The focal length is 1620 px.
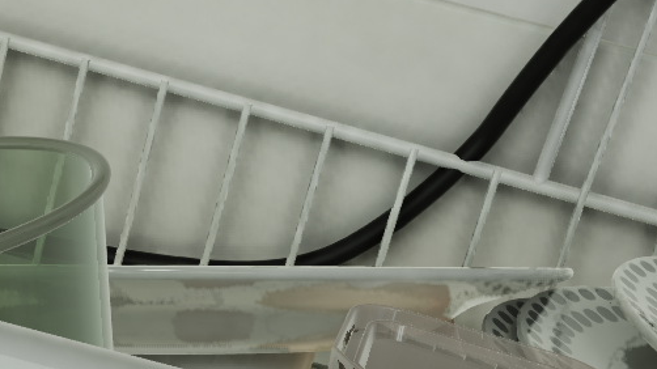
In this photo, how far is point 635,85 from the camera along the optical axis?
654 millimetres

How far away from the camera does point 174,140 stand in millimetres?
672

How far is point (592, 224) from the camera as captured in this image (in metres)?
0.667

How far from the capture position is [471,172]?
651mm

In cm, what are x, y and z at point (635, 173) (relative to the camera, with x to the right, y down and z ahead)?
(12.4, -0.5, 66.1)

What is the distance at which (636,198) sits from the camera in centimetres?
66.3

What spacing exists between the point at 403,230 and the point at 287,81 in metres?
0.079

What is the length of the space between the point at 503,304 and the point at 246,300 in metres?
0.108

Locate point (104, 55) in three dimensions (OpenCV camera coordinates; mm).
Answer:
(-93, -54, 666)

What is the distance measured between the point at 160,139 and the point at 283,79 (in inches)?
2.28

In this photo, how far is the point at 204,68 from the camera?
665 mm

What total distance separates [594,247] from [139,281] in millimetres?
312

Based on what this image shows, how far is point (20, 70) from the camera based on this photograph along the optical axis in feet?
2.196

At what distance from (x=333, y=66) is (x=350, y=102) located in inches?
0.65

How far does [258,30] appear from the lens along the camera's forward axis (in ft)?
2.165

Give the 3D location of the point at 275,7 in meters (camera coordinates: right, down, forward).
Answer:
(-0.022, -0.072, 0.657)

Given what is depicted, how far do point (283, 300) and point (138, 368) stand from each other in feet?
0.630

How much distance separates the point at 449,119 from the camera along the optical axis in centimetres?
66.2
